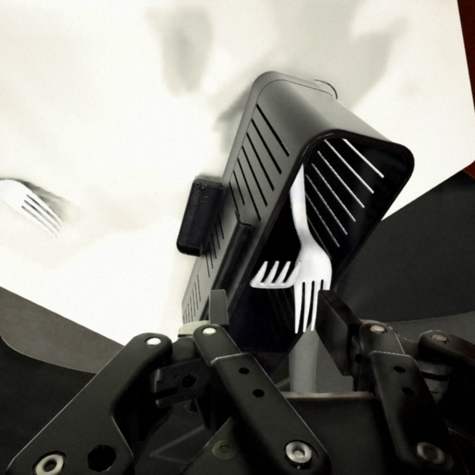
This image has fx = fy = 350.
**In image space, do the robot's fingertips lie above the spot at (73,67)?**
no

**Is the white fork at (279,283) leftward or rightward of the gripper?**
right

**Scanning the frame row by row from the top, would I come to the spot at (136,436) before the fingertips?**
no

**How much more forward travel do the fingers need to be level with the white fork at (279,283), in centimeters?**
2.9 centimeters

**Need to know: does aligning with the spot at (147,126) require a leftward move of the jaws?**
yes

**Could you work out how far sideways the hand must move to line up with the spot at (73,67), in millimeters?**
left by 115 millimeters

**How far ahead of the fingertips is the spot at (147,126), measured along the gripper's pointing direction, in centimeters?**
11.3 centimeters

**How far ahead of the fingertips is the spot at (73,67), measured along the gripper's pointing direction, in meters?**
0.093 meters

